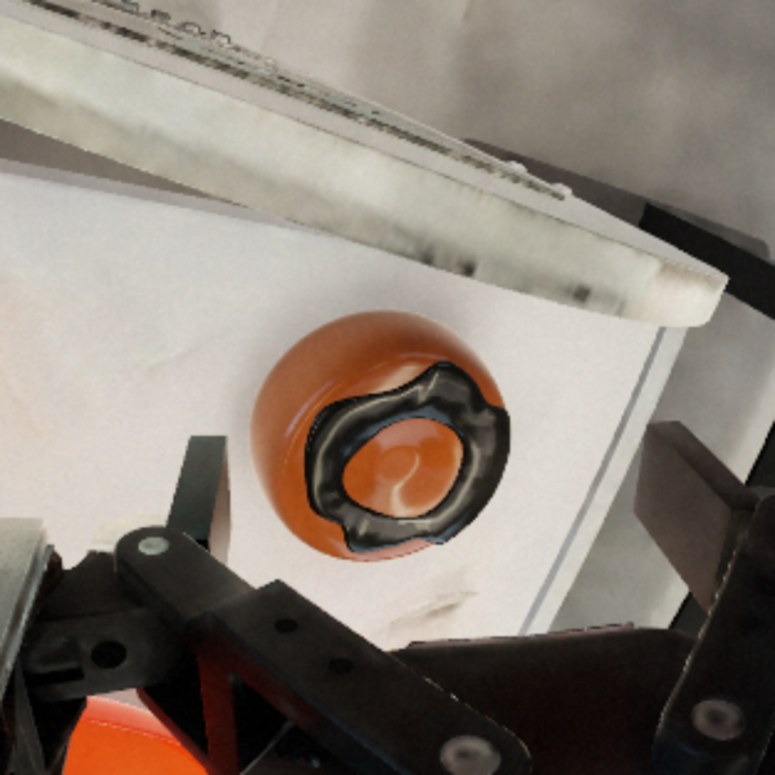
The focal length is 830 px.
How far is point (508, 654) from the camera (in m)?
0.09
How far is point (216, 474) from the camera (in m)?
0.14
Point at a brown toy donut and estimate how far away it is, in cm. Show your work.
Location: (328, 422)
Edge pixels: (257, 480), (500, 389)
Size in pixels = sqrt((500 - 257)^2 + (480 - 389)^2) = 259 px
True size ≈ 5.7 cm
Depth = focal length * true size / size in pixels = 830 * 5.7 / 259 = 18.3 cm
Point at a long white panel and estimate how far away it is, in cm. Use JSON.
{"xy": [377, 164], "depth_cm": 12.4}
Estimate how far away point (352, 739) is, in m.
0.07
